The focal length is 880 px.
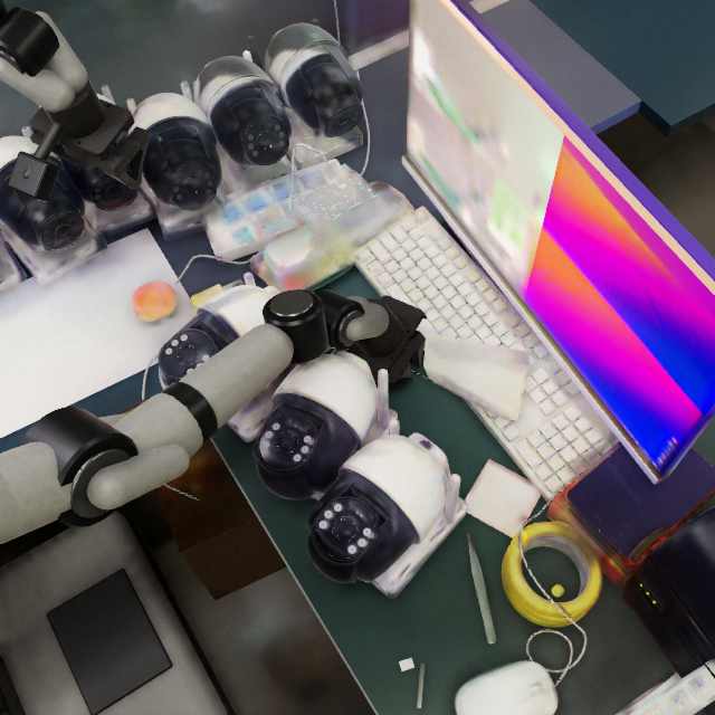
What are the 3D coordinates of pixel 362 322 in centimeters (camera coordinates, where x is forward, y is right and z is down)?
(95.9, 0.6, -3.9)

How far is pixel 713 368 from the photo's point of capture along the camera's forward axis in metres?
0.776

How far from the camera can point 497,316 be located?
1160mm

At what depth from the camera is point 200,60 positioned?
1.452 metres

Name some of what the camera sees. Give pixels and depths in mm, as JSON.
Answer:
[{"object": "translucent plastic bag", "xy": [373, 211], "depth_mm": 1243}, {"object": "slim pointed utensil", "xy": [484, 599], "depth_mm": 999}, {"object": "monitor", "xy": [604, 325], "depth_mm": 916}]

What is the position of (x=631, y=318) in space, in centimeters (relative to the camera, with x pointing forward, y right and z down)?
(86.2, 27.0, -3.8)

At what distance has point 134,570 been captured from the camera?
5.126 feet

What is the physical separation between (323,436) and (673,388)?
354 mm

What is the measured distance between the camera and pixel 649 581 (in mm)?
930

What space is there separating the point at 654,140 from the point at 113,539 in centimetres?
164.3

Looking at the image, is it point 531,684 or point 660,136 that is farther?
point 660,136

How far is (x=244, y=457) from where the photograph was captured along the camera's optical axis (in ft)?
3.608

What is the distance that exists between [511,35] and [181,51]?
550 millimetres

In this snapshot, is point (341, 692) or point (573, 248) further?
point (341, 692)

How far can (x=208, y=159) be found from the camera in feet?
3.717

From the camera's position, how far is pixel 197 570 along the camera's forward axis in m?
1.541

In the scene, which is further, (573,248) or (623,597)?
(623,597)

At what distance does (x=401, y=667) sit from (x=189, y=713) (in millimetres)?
621
